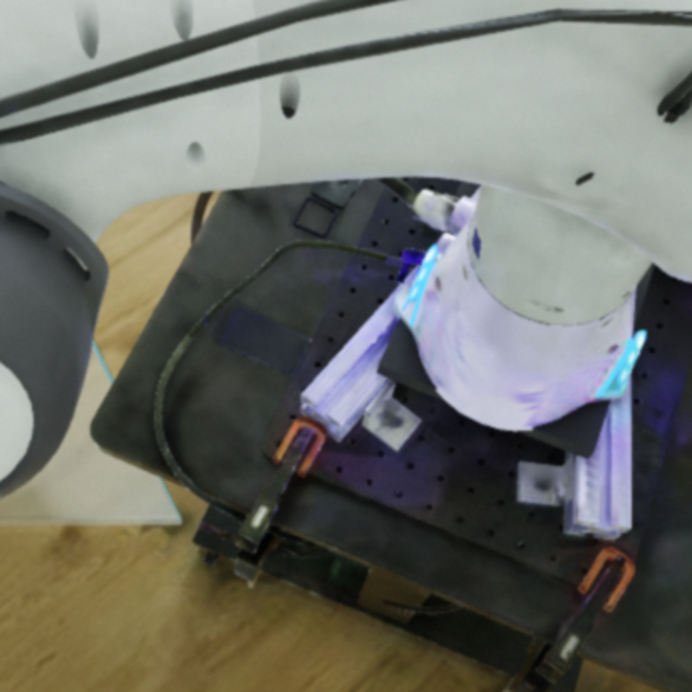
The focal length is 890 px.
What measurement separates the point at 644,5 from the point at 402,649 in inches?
47.41

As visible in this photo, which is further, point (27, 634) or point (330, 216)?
point (27, 634)

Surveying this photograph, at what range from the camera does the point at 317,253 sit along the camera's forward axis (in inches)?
31.22

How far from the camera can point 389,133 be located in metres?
0.325

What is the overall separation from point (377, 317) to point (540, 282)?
0.218 m

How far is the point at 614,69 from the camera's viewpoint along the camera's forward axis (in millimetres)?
314

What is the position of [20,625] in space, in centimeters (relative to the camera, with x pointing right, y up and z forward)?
(-49.9, -43.0, 135.0)

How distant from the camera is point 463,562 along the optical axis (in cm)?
68.2

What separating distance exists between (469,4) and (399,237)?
483mm

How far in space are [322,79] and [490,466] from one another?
45.8cm

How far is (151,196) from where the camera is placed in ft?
1.085

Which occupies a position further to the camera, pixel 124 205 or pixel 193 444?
pixel 193 444

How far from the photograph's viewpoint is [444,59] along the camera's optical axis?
0.311 metres

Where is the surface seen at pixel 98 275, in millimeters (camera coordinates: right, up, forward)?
(-83, 24, 299)

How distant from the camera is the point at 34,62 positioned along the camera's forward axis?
28.1 centimetres

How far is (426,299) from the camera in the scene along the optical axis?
63.8 cm

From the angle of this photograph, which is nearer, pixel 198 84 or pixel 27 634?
pixel 198 84
